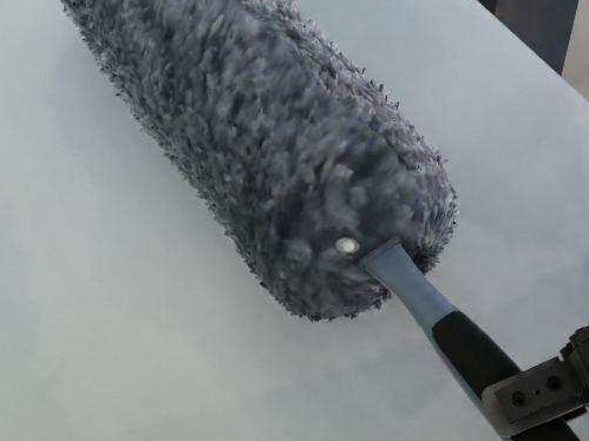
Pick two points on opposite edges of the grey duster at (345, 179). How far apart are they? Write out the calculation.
Actual span ≈ 10.8 cm
Edges: (244, 259), (414, 126)
Span in pixels = √((414 - 244)² + (259 - 126)²) = 216 px
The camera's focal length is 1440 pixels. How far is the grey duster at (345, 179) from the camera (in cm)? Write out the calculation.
Depth = focal length · actual span / span in pixels = 1440 · 10.8 / 216 = 72.0 cm
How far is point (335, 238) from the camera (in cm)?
67.9
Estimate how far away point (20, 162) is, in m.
0.84
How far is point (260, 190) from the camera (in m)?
0.69
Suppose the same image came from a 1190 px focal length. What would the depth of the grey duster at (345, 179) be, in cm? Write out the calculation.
Depth = focal length · actual span / span in pixels = 1190 · 10.8 / 216 = 59.5 cm
